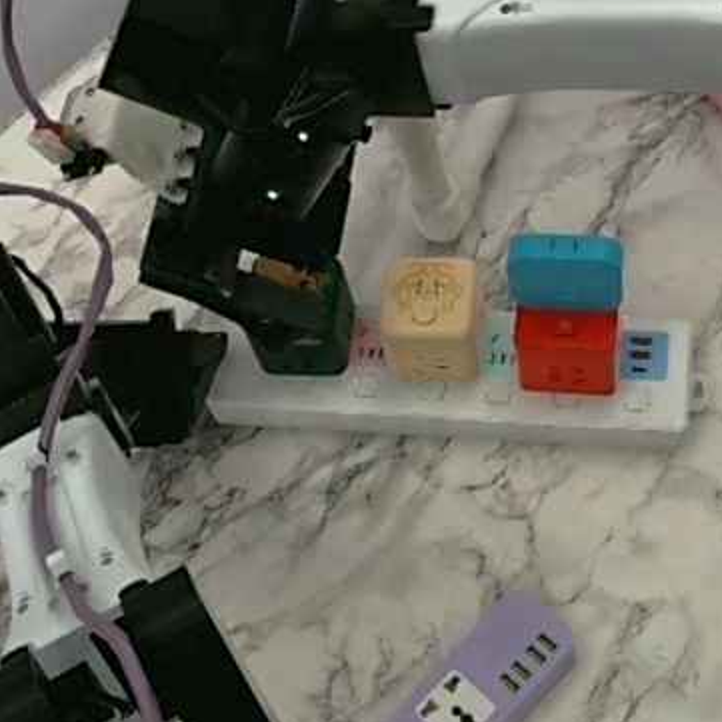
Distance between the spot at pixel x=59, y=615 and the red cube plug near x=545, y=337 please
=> 417 mm.
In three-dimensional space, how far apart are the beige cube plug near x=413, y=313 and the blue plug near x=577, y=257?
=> 115 mm.
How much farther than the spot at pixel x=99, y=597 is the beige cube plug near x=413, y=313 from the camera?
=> 366 mm.
